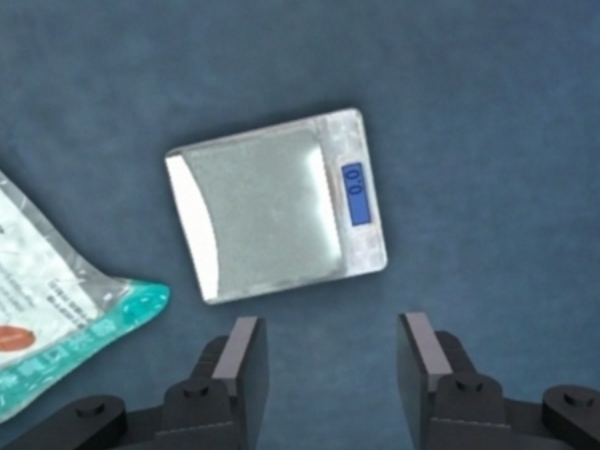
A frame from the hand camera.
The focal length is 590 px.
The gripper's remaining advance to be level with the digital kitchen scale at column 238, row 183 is 23 centimeters.
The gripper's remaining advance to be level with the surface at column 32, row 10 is 24 centimeters.
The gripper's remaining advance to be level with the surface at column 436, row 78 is 24 centimeters.
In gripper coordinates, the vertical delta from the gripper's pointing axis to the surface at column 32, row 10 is 11 centimeters up.
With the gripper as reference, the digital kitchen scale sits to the left.
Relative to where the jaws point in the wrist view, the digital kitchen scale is 1 centimeter up.
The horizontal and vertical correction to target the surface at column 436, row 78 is 7 centimeters right and 7 centimeters up.
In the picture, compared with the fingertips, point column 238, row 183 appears higher.
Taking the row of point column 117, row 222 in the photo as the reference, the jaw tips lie below it.
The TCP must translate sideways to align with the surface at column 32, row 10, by 18 centimeters left.
